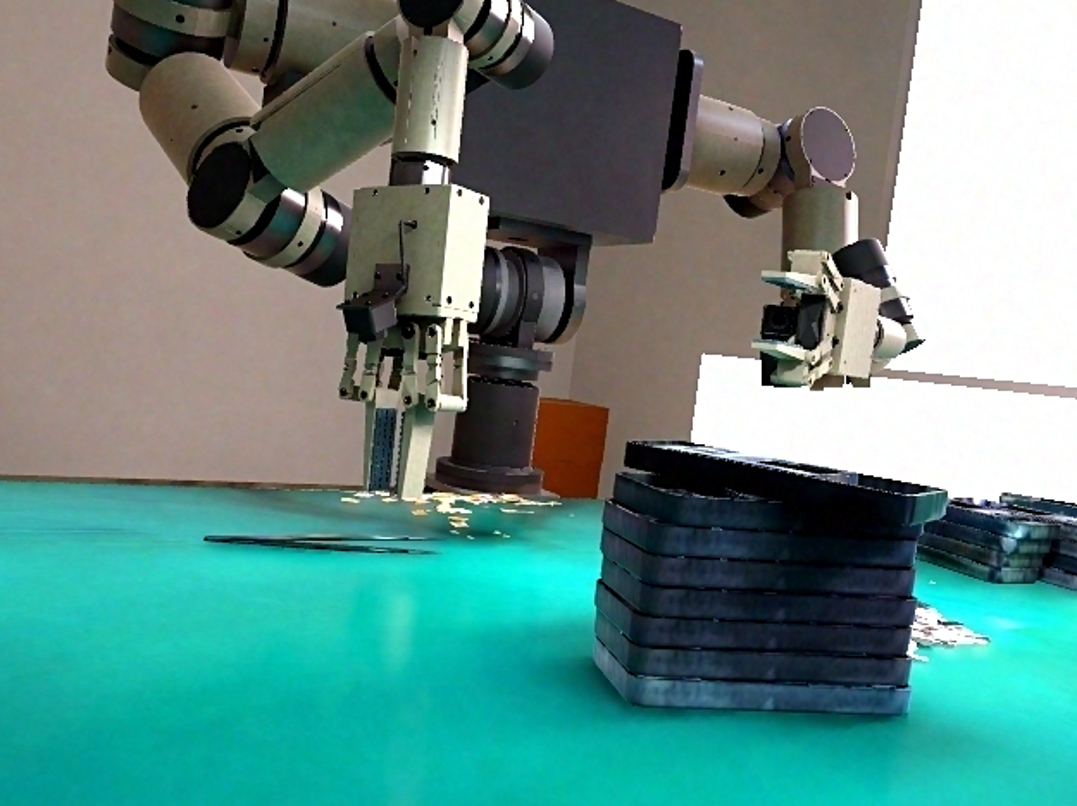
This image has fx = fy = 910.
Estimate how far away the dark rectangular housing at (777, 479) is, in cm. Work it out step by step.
Physical span ≈ 13.4 cm
Endpoints: (625, 451), (945, 511)
Span in the image = sqrt((945 - 625)^2 + (511 - 451)^2) = 326 px
Distance = focal length * physical span / span in the image = 910 * 13.4 / 326 = 37.4 cm
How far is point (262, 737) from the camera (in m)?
0.299
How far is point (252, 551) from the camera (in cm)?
53.0
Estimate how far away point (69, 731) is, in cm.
28.8
